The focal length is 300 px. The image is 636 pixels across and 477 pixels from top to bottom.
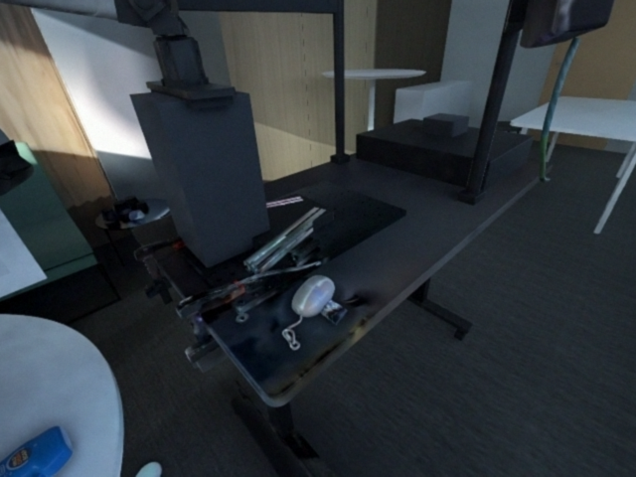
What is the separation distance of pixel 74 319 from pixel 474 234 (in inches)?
80.75

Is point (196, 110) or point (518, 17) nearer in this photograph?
point (518, 17)

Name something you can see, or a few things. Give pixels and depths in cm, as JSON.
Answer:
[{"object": "white mouse", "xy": [315, 288], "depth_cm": 47.7}]

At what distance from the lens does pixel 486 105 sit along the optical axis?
0.647 m

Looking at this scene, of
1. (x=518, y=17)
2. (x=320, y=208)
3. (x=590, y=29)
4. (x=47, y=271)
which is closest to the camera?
(x=590, y=29)

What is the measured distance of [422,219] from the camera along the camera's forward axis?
703 mm

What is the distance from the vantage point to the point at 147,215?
2.038 m

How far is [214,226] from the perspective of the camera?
0.545m

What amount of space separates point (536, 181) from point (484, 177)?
9.53 inches

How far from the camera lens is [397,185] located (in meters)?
0.884

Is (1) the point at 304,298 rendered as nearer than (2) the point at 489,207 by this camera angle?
Yes

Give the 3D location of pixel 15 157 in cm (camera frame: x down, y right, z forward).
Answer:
(-13.0, -48.4, 51.6)

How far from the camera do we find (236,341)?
1.442 feet

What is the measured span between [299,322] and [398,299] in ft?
0.565

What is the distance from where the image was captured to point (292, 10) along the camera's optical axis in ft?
2.668

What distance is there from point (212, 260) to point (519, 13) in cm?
55.8

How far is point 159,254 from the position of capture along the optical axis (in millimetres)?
646

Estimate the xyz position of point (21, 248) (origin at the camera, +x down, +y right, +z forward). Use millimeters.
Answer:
(23, -631, 685)
